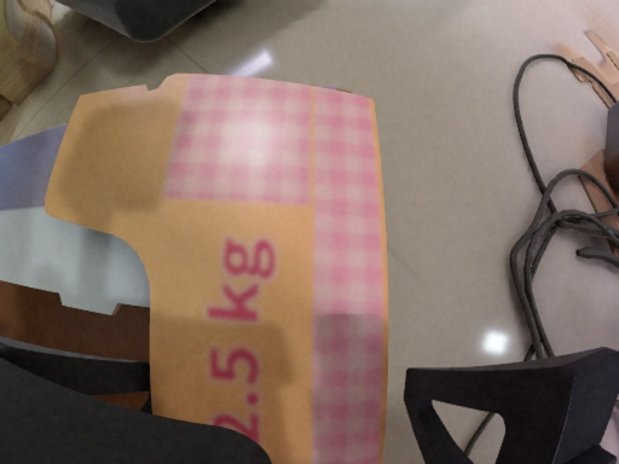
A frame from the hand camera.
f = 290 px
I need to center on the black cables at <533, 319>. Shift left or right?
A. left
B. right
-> B. right
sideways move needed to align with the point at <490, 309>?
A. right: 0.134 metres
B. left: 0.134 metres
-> A. right: 0.134 metres
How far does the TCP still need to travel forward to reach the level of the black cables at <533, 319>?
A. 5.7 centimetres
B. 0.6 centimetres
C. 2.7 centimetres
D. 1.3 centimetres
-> A. 5.7 centimetres
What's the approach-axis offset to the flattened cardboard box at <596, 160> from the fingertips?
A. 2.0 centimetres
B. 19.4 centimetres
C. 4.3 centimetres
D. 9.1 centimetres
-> D. 9.1 centimetres
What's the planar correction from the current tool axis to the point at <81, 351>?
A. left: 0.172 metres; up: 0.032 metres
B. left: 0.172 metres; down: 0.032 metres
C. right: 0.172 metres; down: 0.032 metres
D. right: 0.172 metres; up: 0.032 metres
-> B. left: 0.172 metres; down: 0.032 metres
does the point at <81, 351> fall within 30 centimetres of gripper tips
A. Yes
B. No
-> A. Yes
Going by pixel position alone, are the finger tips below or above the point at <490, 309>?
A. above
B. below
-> B. below
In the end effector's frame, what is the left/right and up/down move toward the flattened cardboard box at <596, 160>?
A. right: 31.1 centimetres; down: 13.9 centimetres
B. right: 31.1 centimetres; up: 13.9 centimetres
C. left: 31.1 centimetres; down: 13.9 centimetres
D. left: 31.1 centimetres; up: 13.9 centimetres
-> B. right: 31.1 centimetres; up: 13.9 centimetres
